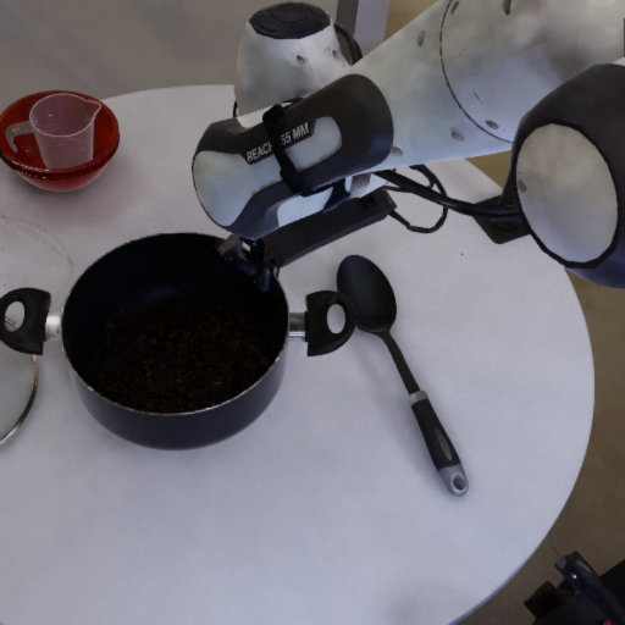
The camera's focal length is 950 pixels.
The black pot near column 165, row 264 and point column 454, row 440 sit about 15.7 inches from each other.
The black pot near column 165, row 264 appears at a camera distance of 44.4 inches.
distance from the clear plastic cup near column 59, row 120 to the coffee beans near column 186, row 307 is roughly 14.2 inches
